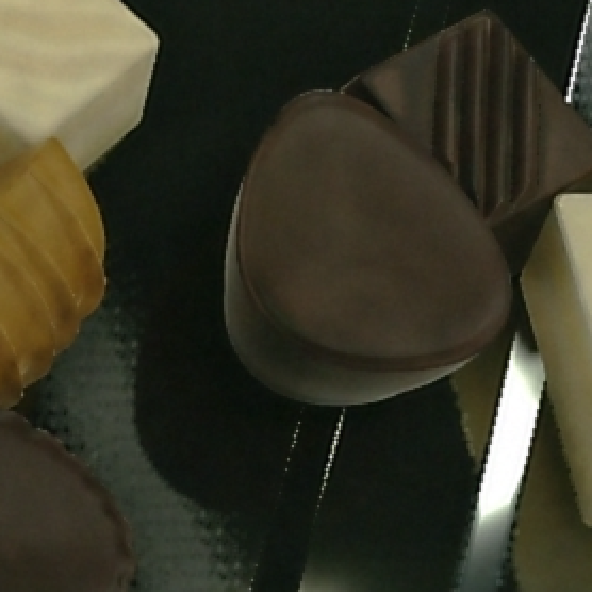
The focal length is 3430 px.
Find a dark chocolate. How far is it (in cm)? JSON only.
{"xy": [424, 292], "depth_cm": 36.9}
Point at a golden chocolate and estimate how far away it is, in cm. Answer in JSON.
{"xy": [20, 228], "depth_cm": 34.9}
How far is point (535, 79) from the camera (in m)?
0.392
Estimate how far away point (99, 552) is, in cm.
33.6
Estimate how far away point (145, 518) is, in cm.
36.1
